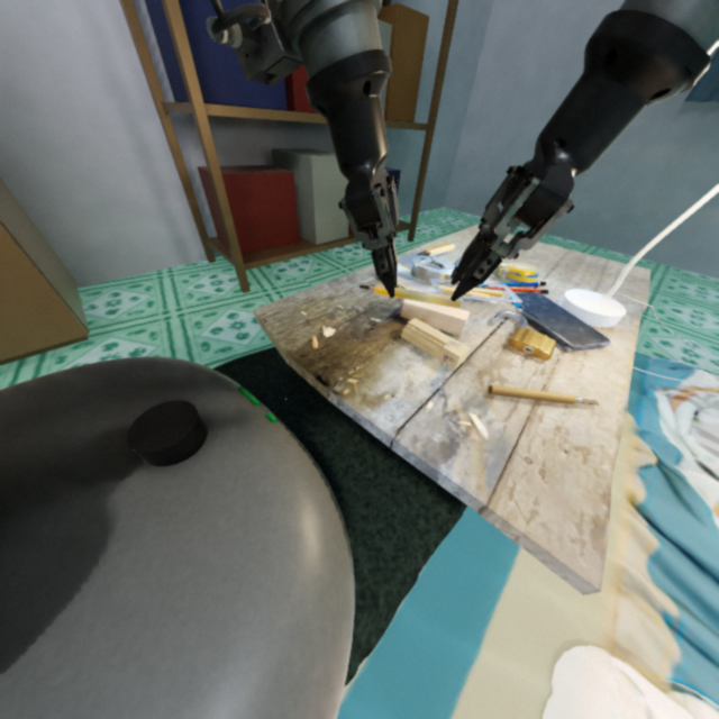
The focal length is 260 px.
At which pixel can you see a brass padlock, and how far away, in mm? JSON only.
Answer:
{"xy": [539, 343], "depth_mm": 401}

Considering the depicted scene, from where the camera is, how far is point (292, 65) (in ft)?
0.719

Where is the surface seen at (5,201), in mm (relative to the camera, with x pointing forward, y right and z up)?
(684, -937, 417)

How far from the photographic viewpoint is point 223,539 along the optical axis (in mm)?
214

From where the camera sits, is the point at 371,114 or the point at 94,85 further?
the point at 94,85

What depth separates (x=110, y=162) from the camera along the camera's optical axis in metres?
0.938

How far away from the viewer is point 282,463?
0.898 feet

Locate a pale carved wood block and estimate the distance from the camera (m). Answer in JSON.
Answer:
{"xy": [442, 351], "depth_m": 0.374}

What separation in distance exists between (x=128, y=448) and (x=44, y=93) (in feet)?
4.131

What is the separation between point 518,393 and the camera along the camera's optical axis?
33.1cm

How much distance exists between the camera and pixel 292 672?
0.174 meters

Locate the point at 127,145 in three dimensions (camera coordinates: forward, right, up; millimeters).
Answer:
(944, -846, 780)

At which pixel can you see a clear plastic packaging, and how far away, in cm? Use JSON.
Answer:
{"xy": [474, 300], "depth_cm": 49.9}

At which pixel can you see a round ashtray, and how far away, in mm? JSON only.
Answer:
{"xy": [442, 266], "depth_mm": 588}

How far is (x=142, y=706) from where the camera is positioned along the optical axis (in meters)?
0.152

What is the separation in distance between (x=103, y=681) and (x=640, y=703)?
0.552 meters

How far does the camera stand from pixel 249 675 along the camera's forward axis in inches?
6.52

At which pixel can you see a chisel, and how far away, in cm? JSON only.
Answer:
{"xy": [439, 299], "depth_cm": 31.1}

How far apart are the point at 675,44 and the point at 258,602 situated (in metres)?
0.439

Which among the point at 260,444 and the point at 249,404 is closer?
the point at 260,444

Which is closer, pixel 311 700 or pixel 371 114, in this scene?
pixel 311 700

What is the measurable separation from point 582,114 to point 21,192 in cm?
147.3

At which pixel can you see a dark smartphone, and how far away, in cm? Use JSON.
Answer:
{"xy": [531, 303], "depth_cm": 50.9}
